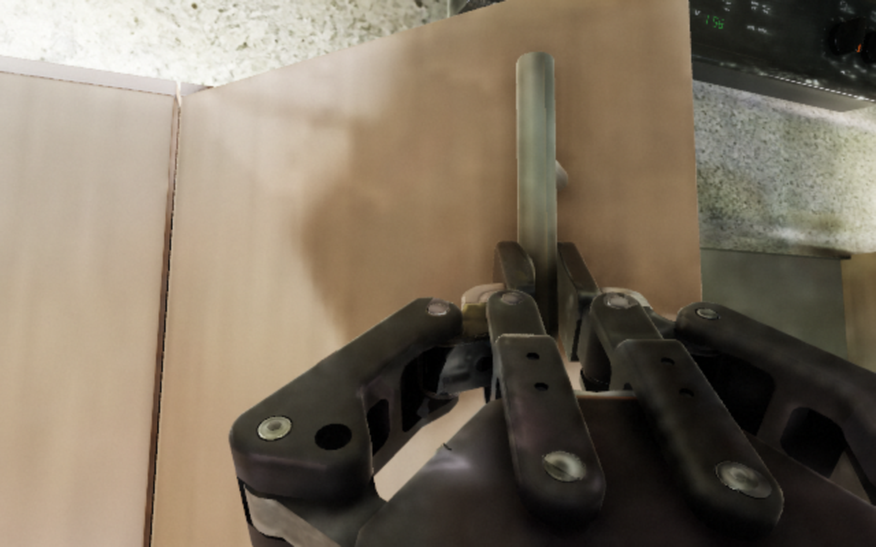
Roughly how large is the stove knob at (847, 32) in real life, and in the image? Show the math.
Real size ≈ 5.3 cm
Edge pixels: (844, 20), (852, 53)
Size in the image = √((852 − 844)² + (53 − 20)²) = 34 px
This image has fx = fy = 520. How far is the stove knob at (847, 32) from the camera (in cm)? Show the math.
Distance from the camera = focal length × real size / size in the image = 520 × 5.3 / 34 = 81.1 cm
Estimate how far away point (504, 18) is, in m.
0.201
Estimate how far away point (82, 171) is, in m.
0.267
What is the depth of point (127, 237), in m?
0.271
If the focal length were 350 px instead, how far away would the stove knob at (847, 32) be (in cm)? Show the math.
Distance from the camera = focal length × real size / size in the image = 350 × 5.3 / 34 = 54.6 cm
